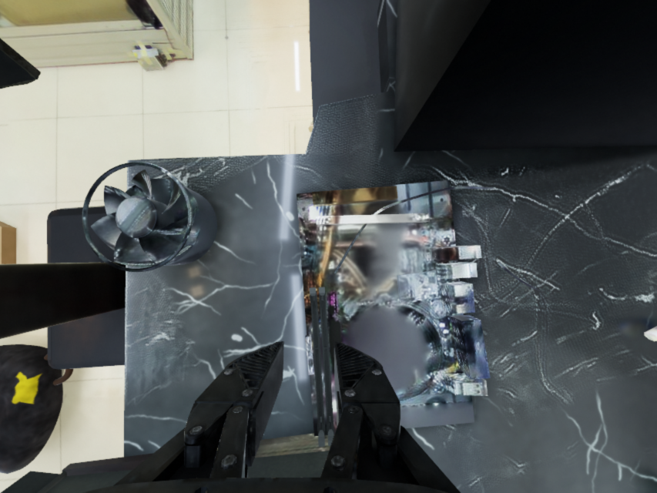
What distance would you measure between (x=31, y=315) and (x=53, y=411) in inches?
30.00

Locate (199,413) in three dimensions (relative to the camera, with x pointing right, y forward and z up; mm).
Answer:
(-48, 88, -63)

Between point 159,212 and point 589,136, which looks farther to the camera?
point 589,136

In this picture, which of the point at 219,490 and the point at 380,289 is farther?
the point at 380,289

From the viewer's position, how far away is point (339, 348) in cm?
15.3

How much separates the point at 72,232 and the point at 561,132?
1.275 metres

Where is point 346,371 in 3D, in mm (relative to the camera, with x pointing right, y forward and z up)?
(10, 121, -65)

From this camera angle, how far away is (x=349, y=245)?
10.29 inches

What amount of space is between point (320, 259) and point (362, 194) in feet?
0.277

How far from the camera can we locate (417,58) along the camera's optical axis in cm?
21.2

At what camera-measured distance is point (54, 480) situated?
0.234 m

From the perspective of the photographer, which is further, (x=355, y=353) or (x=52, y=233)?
(x=52, y=233)

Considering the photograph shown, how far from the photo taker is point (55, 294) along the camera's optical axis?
1.804 feet

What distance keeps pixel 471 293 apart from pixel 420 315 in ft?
0.184

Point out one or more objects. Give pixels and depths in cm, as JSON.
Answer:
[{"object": "black cooling fan", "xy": [150, 226], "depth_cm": 20.6}]

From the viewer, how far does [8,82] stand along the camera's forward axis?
5.10 inches

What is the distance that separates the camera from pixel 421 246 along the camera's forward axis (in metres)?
0.263

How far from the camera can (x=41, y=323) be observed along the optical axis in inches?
20.46
